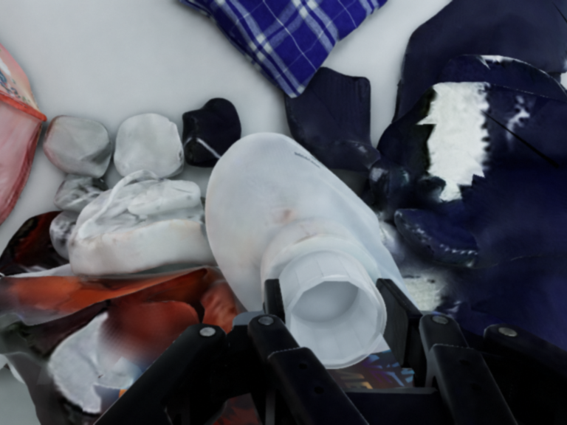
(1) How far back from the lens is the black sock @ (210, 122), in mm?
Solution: 407 mm
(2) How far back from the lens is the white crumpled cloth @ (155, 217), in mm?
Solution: 326 mm
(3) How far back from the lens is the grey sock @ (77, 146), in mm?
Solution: 411 mm
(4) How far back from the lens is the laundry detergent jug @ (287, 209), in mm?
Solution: 202 mm
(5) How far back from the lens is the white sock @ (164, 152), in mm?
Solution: 410 mm
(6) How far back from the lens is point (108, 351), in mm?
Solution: 253 mm
